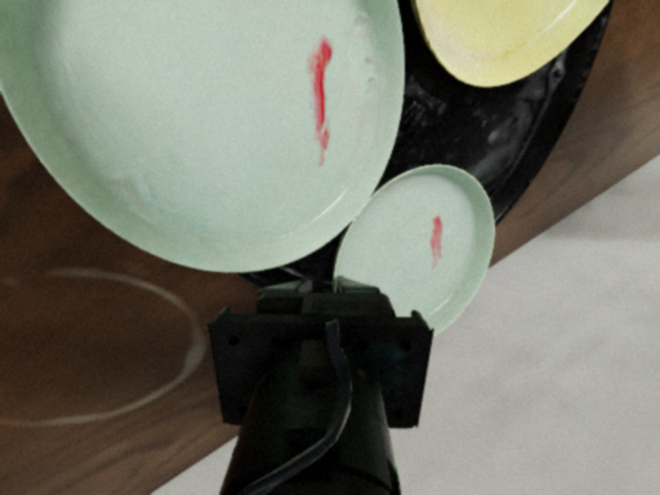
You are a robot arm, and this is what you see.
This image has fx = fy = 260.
The range from the camera to the spot at pixel (588, 266) is 34.5 cm.
The picture puts the spot at pixel (504, 369) at a depth of 29.1 cm.
A string stretched from the spot at pixel (582, 460) to the spot at pixel (436, 319) would measure 15.9 cm.
Of the spot at pixel (544, 285) and the spot at pixel (539, 94), the camera is closer to the spot at pixel (539, 94).
The range from the camera to the spot at pixel (14, 230) is 13.9 cm.
